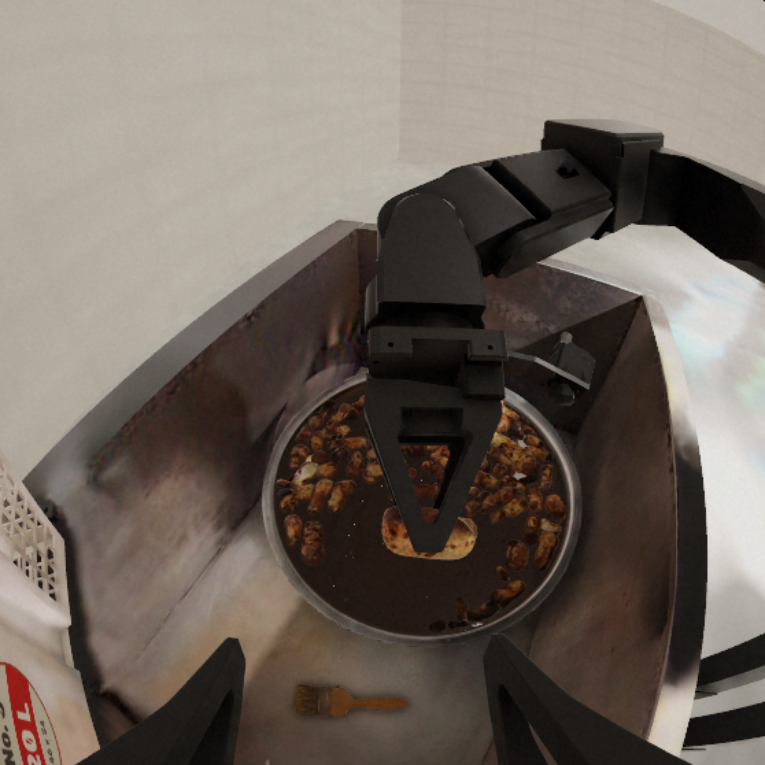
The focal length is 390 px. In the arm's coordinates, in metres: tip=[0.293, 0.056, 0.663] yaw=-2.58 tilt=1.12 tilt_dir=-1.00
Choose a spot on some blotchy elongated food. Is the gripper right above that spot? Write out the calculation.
Blotchy elongated food: at (396, 540)
Where the gripper would land: (358, 688)
Offset right in the picture ≈ 0.017 m
Offset up in the picture ≈ 0.063 m
Picture right, in the arm's axes = (cos(yaw), sin(yaw)) = (cos(-2.58), sin(-2.58)) = (-0.846, -0.533)
Picture up, in the arm's axes = (-sin(yaw), cos(yaw)) = (0.533, -0.846)
Move = offset right × picture right + offset up × picture up = 0.017 × (-0.846, -0.533) + 0.063 × (0.533, -0.846) = (0.019, -0.062) m
Goal = tip + move = (0.293, 0.056) + (0.019, -0.062) = (0.312, -0.006) m
Length of the move = √(0.019² + (-0.062)²) = 0.065 m
Lined up (within 0.02 m)? 0.065 ≥ 0.02, so no
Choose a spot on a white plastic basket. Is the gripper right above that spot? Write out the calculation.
White plastic basket: at (7, 640)
Where the gripper would land: (358, 688)
Offset right in the picture ≈ -0.218 m
Offset up in the picture ≈ -0.027 m, after correcting for the viewing angle (in raw pixels, the point is above the landing spot)
Picture right, in the arm's axes = (cos(yaw), sin(yaw)) = (cos(-2.58), sin(-2.58)) = (-0.846, -0.533)
Picture up, in the arm's axes = (-sin(yaw), cos(yaw)) = (0.533, -0.846)
Move = offset right × picture right + offset up × picture up = -0.218 × (-0.846, -0.533) + (-0.027) × (0.533, -0.846) = (0.170, 0.139) m
Goal = tip + move = (0.293, 0.056) + (0.170, 0.139) = (0.463, 0.195) m
Length of the move = √(0.170² + 0.139²) = 0.220 m
Lined up (within 0.02 m)? 0.220 ≥ 0.02, so no
